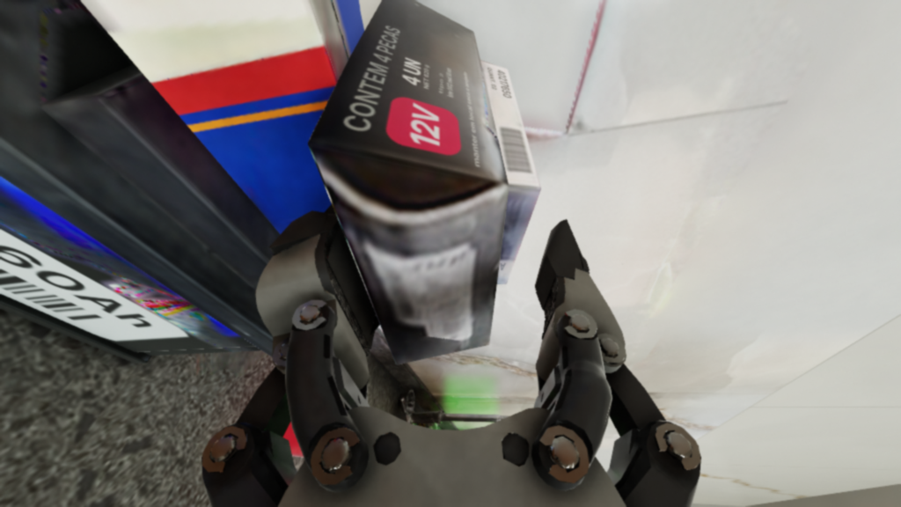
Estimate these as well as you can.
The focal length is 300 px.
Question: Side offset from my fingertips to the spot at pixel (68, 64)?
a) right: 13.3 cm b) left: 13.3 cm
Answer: b

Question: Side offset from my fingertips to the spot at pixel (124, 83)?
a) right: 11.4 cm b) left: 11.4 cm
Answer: b

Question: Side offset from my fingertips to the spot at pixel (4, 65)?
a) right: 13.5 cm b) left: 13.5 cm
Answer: b

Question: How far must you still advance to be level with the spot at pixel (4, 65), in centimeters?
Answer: 0.5 cm

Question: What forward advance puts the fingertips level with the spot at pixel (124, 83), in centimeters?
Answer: 1.5 cm

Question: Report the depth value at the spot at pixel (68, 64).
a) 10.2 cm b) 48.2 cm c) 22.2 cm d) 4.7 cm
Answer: a

